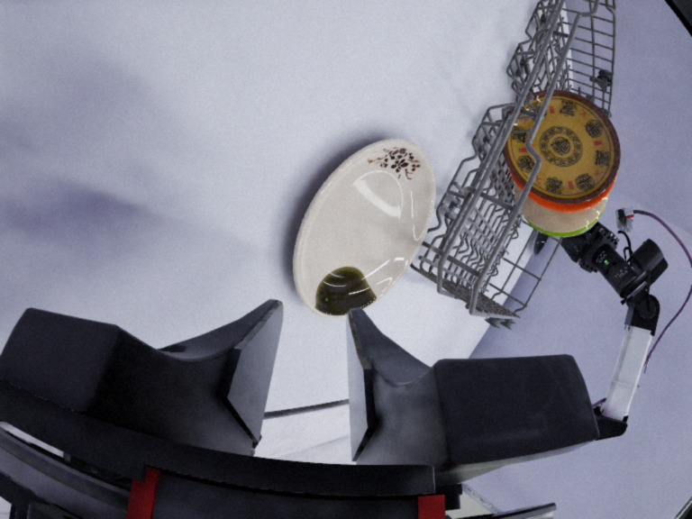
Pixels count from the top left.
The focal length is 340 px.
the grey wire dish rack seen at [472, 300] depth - 0.248 m
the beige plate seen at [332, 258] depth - 0.262 m
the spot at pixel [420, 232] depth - 0.312 m
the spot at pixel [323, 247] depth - 0.248 m
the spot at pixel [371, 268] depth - 0.306 m
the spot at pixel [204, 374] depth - 0.065 m
